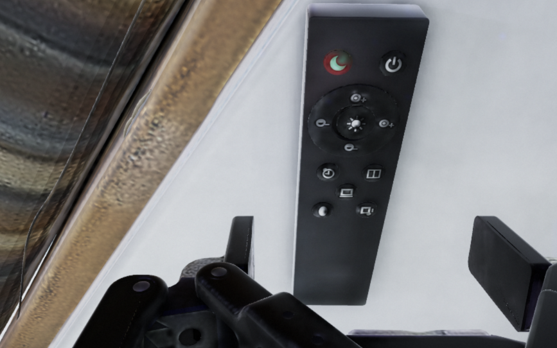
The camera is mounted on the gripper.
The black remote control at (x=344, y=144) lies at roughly 17.1 cm from the camera.
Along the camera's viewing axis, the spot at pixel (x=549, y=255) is 23.7 cm out.
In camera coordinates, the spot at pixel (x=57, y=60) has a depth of 22.4 cm.
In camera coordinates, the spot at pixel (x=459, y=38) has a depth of 16.4 cm.
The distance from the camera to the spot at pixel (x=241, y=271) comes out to 11.4 cm.
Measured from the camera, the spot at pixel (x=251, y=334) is 9.1 cm away.
